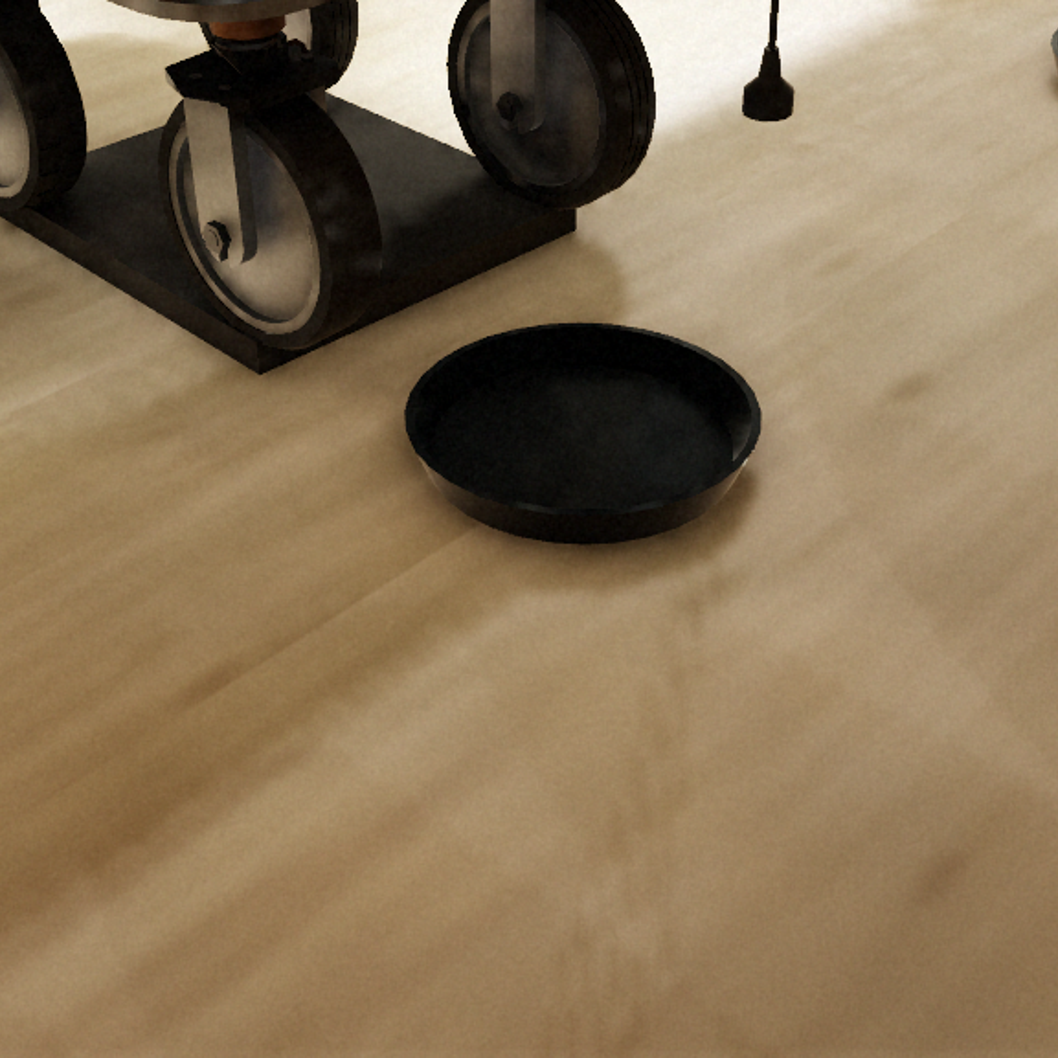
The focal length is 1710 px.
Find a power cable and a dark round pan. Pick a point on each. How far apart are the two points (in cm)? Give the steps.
Power cable: pixel (776, 90), depth ≈ 112.0 cm
Dark round pan: pixel (658, 452), depth ≈ 107.8 cm
Gap in the image plane ≈ 25.2 cm
Depth gap = 112.0 − 107.8 = 4.2 cm
Distance = √(gap in the image plane² + depth gap²) = √(25.2² + 4.2²) = 25.5 cm
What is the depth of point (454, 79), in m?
1.324
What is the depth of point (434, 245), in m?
1.270
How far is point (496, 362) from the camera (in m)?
1.152
